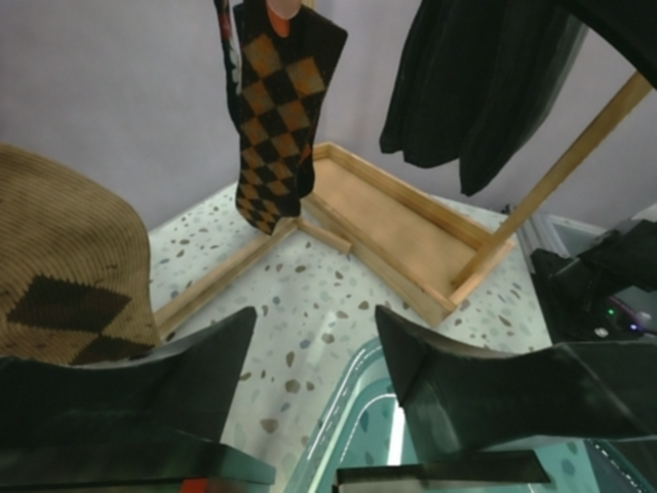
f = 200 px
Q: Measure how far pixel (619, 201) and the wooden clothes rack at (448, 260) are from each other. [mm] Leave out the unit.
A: 477
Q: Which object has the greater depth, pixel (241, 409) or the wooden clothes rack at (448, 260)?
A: wooden clothes rack at (448, 260)
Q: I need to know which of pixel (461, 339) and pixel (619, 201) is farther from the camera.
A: pixel (619, 201)
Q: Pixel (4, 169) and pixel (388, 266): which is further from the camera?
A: pixel (388, 266)
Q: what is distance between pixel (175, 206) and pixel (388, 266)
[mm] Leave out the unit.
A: 474
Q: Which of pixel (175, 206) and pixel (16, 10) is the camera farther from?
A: pixel (175, 206)
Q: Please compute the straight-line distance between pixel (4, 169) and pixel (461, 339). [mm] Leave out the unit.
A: 417
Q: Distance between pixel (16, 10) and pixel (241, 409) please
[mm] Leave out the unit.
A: 503
